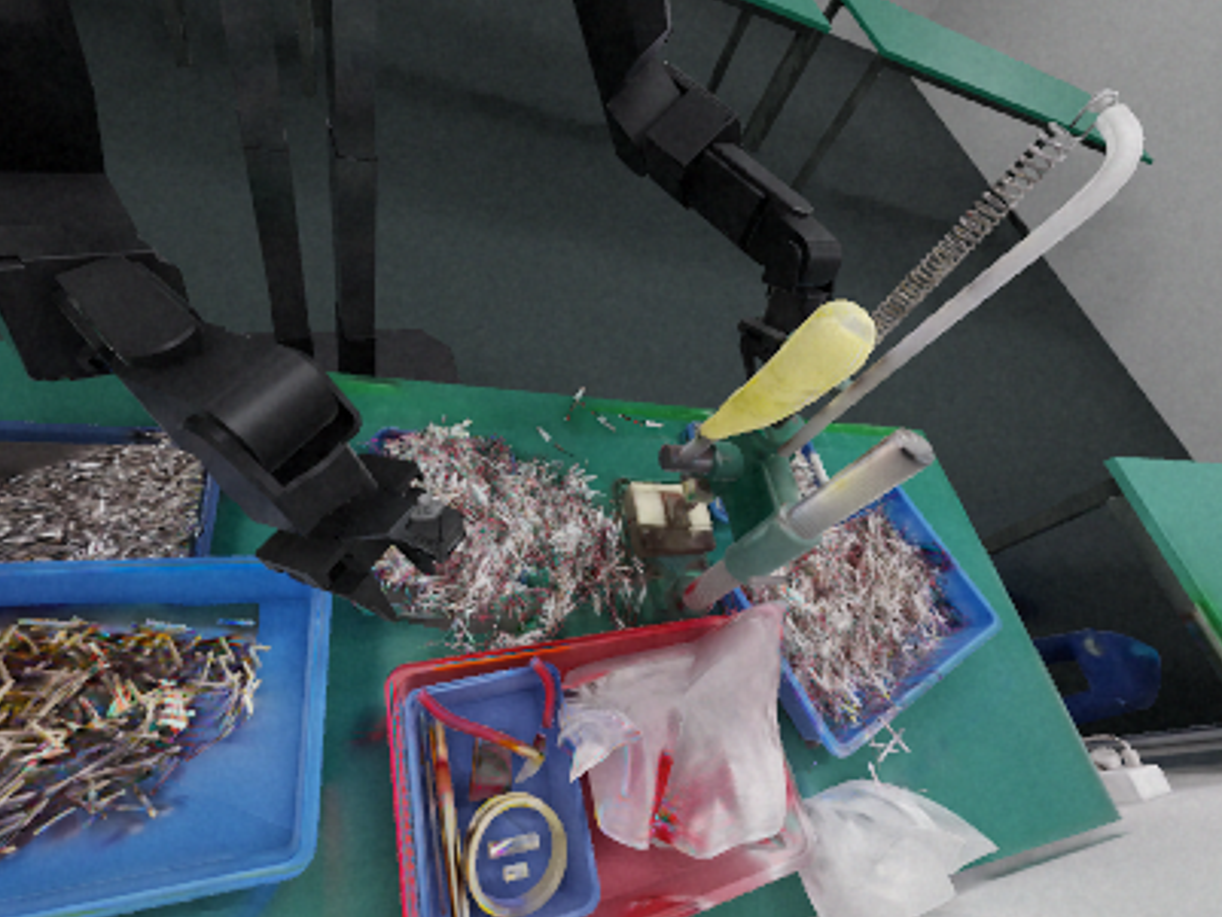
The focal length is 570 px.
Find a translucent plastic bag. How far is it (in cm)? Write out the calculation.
Position in the image: (638, 720)
Edges: (663, 646), (732, 846)
Apparent size = sqrt((732 - 663)^2 + (846 - 646)^2) = 212 px
Real size ≈ 19.5 cm
Depth = focal length * real size / apparent size = 570 * 19.5 / 212 = 52.4 cm
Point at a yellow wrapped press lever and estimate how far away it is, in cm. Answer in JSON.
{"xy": [781, 388], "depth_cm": 38.6}
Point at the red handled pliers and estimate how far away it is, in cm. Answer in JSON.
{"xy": [440, 711], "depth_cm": 49.0}
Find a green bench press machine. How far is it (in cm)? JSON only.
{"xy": [781, 537], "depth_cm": 49.0}
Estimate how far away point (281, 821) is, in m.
0.471
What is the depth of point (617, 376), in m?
1.922
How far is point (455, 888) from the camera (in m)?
0.477
